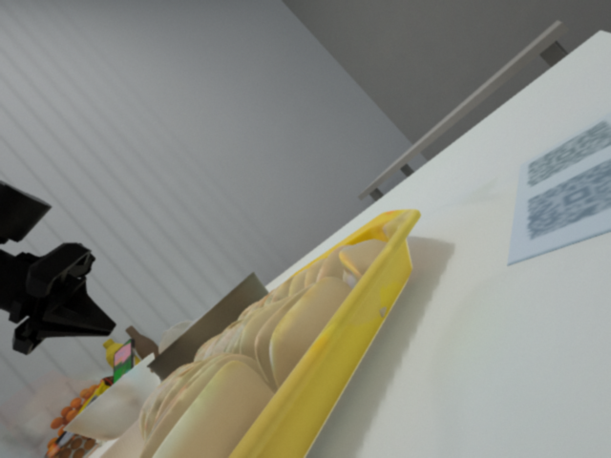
| farther from viewpoint the spot at pixel (x=91, y=318) vs the yellow tray seen at (x=304, y=419) | The spot at pixel (x=91, y=318) |
| distance camera to the spot at pixel (x=240, y=409) | 3 inches |
| real distance the yellow tray seen at (x=304, y=419) to the spot at pixel (x=9, y=272) | 17 inches |
| depth diff the spot at pixel (x=9, y=272) - the spot at pixel (x=361, y=349) | 9 inches |
| the spot at pixel (x=91, y=318) ↔ the spot at pixel (x=361, y=349) distance | 16 inches |
| the spot at pixel (x=323, y=395) distance from viewpoint | 3 inches |
